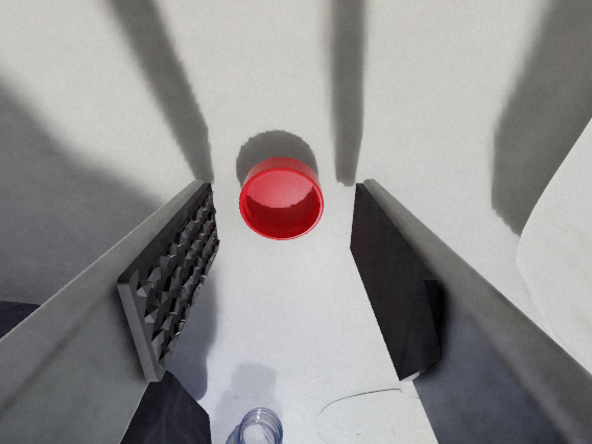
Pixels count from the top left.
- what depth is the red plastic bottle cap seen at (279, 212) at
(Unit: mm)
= 111
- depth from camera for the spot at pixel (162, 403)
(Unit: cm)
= 14.0
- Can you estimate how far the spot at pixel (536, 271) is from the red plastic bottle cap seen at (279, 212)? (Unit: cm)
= 8.6
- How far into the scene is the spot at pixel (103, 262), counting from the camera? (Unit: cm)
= 4.5
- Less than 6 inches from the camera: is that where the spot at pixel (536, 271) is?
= Yes.
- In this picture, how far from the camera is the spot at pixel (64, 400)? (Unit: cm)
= 3.3
